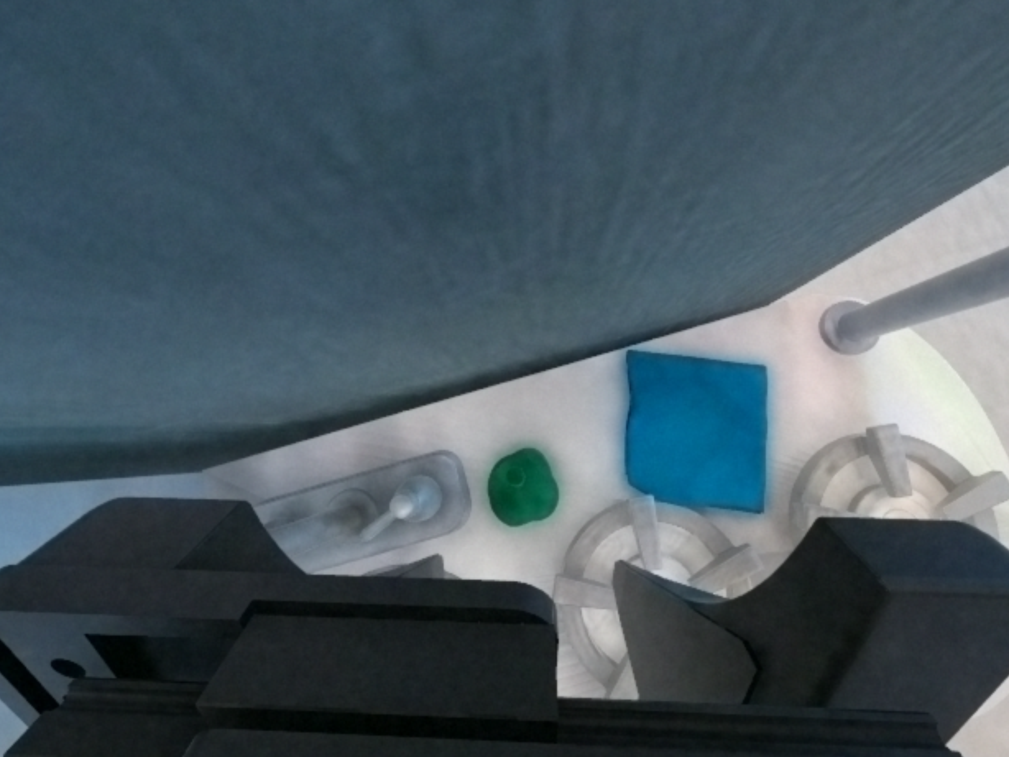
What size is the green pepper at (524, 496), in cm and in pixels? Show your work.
True size ≈ 4.5 cm
Edges: (510, 454), (532, 520)
Size in the image = √((532 - 510)² + (520 - 454)²) = 70 px
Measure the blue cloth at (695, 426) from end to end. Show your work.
True size ≈ 10.6 cm
Edges: (693, 507), (697, 358)
Size in the image = √((697 - 693)² + (507 - 358)²) = 149 px
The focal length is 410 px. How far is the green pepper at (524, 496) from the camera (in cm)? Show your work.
Depth = focal length · true size / size in the image = 410 · 4.5 / 70 = 26.4 cm
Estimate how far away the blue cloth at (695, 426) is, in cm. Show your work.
Depth = focal length · true size / size in the image = 410 · 10.6 / 149 = 29.2 cm
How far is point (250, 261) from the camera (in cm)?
10.6
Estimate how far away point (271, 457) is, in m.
0.310
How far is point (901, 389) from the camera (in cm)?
29.9
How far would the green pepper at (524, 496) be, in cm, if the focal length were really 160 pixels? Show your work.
Depth = focal length · true size / size in the image = 160 · 4.5 / 70 = 10.3 cm
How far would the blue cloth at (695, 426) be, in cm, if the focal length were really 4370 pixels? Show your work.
Depth = focal length · true size / size in the image = 4370 · 10.6 / 149 = 310.9 cm
